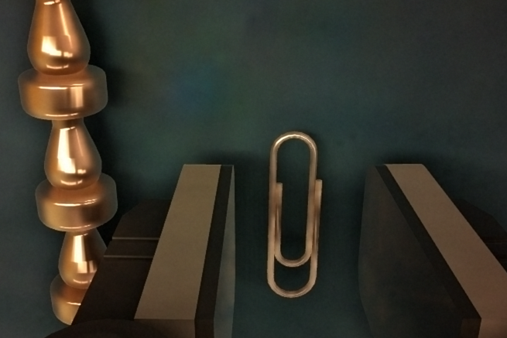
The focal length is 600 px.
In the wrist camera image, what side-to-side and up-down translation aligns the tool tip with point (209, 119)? Go 1.3 cm left and 1.4 cm up.
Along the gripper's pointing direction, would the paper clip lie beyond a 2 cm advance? no
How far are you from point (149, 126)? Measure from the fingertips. About 2.9 cm.
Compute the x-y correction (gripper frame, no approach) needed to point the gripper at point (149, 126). Shift 2.2 cm left and 1.3 cm up.
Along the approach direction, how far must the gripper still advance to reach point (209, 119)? 1.3 cm.
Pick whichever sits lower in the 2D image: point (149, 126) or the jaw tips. In the 2D image, the jaw tips appear lower than point (149, 126).
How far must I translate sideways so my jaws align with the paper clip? For the paper clip: 0.3 cm left.
